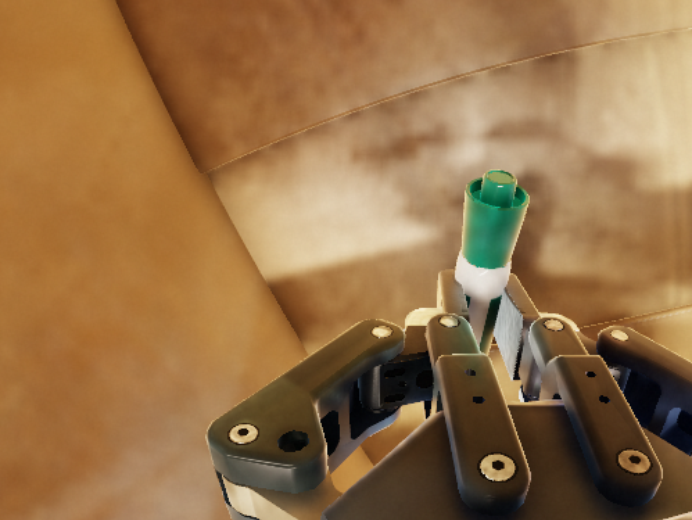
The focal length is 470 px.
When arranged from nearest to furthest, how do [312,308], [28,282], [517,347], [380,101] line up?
1. [28,282]
2. [517,347]
3. [380,101]
4. [312,308]

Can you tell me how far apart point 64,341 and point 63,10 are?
0.351 feet

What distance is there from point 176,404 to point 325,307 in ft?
0.28

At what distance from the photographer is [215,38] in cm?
15.0

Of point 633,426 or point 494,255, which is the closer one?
point 633,426

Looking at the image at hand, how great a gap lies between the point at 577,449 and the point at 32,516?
122mm

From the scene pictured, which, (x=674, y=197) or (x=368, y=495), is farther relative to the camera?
(x=674, y=197)

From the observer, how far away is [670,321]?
16.5 centimetres

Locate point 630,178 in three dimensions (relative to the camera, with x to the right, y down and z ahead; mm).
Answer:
(99, -31, 145)

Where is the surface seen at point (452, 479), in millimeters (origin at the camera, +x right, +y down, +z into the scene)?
(18, 37, 73)

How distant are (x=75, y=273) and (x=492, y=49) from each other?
0.14 m

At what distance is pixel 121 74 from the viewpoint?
0.487 feet

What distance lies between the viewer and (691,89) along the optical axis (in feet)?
0.40

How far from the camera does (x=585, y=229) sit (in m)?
0.16

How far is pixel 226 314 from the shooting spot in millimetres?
177

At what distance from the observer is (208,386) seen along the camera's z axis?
0.514ft

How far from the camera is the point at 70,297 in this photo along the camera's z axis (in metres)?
0.11

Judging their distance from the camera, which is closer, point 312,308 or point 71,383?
point 71,383

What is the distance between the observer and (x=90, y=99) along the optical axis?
0.439 feet

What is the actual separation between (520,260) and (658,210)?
0.188 feet

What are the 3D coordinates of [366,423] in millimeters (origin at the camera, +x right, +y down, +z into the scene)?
(5, 42, 118)

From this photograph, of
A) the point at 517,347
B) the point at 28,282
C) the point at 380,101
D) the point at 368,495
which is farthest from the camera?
the point at 380,101

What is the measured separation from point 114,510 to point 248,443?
0.06 meters
